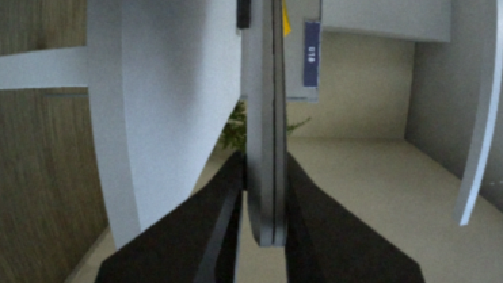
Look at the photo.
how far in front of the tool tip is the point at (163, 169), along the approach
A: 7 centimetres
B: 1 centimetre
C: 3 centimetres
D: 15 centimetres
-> A
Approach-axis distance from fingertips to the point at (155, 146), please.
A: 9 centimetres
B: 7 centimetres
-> B
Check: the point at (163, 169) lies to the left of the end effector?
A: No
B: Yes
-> B
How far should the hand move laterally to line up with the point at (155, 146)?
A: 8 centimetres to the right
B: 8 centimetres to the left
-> B
